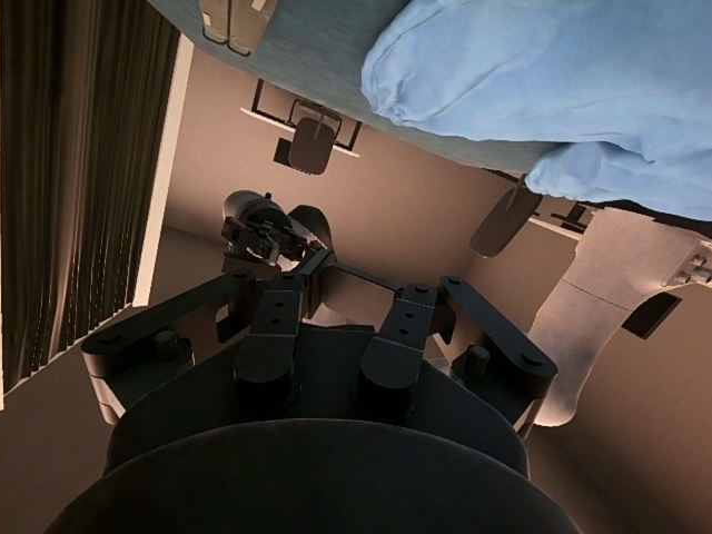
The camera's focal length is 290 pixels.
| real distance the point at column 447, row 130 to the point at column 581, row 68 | 18.0 centimetres |
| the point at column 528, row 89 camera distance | 19.7 centimetres |
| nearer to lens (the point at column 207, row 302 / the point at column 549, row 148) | The point at column 207, row 302 |
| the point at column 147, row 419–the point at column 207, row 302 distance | 4.3 centimetres |
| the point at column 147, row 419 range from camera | 5.2 centimetres |
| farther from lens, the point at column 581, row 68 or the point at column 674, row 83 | The point at column 581, row 68 |
